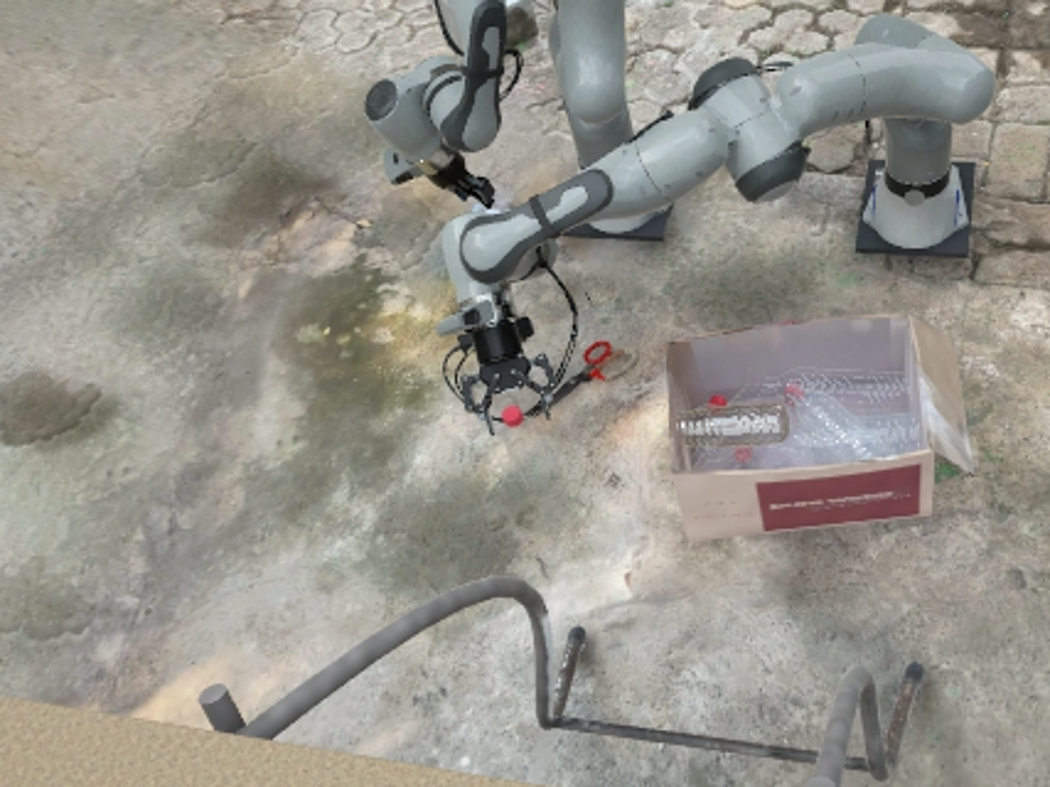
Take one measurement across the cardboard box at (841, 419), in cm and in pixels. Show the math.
Actual span ~ 44.3 cm
Edge pixels: (669, 439), (963, 406)
Apparent span = sqrt((963 - 669)**2 + (439 - 406)**2) = 296 px
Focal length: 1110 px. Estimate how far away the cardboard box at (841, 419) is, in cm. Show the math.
Depth = focal length * actual span / apparent span = 1110 * 44.3 / 296 = 166.1 cm
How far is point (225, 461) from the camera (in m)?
2.000
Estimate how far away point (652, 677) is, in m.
1.612
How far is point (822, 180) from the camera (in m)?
2.151
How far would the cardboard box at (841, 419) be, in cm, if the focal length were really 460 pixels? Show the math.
Depth = focal length * actual span / apparent span = 460 * 44.3 / 296 = 68.8 cm
